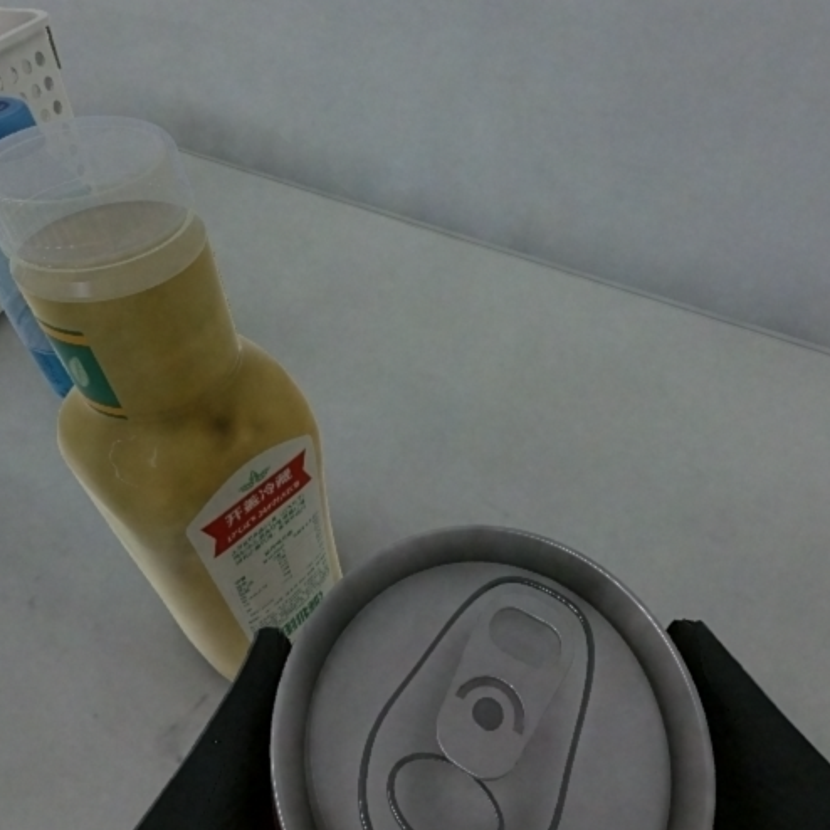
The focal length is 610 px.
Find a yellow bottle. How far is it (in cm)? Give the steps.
Position in the image: (180, 499)
Edges: (81, 484), (285, 368)
Apparent size = √((285 - 81)² + (484 - 368)²) = 235 px
Physical size ≈ 6.2 cm
Depth = focal length × physical size / apparent size = 610 × 6.2 / 235 = 16.1 cm
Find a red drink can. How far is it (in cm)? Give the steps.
Position in the image: (417, 803)
Edges: (272, 727), (707, 727)
Apparent size = 707 - 272 = 435 px
Physical size ≈ 5.4 cm
Depth = focal length × physical size / apparent size = 610 × 5.4 / 435 = 7.6 cm
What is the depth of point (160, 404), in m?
0.15
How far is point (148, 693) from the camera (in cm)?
24.2
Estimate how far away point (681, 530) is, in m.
0.29
